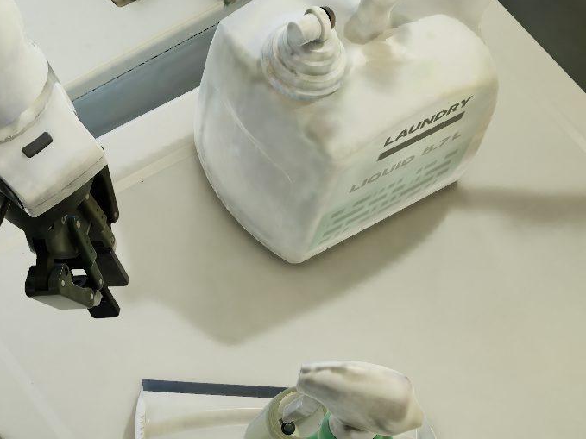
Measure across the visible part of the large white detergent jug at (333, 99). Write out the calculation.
Actual size ~ 26.3 cm
Endpoints: (203, 168), (482, 21)
Apparent size = sqrt((482 - 203)**2 + (168 - 21)**2) = 315 px
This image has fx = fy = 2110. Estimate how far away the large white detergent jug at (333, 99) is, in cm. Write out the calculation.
Distance = focal length * actual size / apparent size = 2110 * 26.3 / 315 = 176.2 cm
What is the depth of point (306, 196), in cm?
166.8
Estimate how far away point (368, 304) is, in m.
1.761
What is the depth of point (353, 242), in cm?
179.4
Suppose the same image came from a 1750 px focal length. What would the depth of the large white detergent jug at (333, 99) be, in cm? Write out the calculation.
Distance = focal length * actual size / apparent size = 1750 * 26.3 / 315 = 146.1 cm
